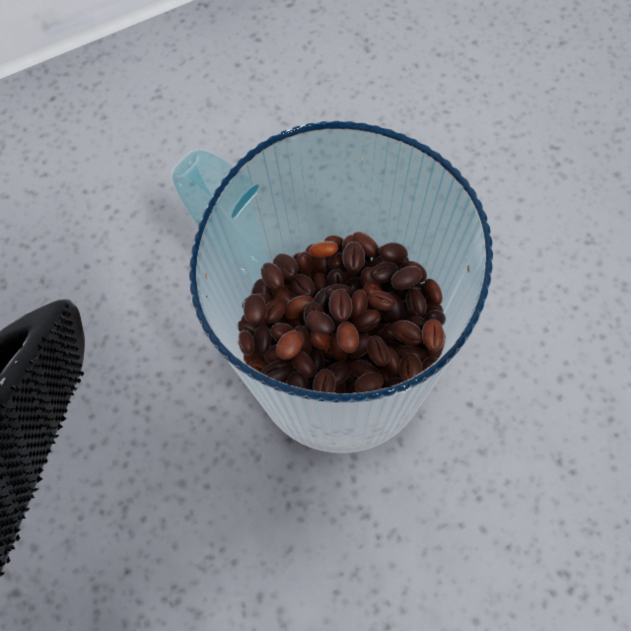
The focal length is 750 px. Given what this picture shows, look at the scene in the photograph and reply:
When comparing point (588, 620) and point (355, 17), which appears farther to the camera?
point (355, 17)

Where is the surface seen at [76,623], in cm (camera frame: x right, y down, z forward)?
(-8.9, 11.5, 28.2)

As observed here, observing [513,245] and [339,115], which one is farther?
[339,115]

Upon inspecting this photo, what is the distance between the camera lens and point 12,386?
0.10 m

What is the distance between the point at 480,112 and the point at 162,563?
0.24 metres

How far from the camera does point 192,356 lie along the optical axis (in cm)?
31.7

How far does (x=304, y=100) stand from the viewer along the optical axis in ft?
1.18

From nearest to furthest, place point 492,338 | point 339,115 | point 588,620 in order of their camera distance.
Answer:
point 588,620
point 492,338
point 339,115

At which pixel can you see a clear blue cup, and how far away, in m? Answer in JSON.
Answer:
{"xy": [295, 175], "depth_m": 0.238}

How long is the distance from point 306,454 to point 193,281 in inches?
4.73

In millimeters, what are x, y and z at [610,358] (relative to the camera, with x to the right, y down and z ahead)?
(122, 18, 311)

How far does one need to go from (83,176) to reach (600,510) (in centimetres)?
26.4

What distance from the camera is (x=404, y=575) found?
0.28 m

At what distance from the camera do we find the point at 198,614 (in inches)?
11.09

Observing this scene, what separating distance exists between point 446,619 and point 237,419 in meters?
0.11

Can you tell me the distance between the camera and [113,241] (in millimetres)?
337

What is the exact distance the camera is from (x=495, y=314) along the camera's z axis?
0.32m

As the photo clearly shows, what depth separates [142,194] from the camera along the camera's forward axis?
345mm
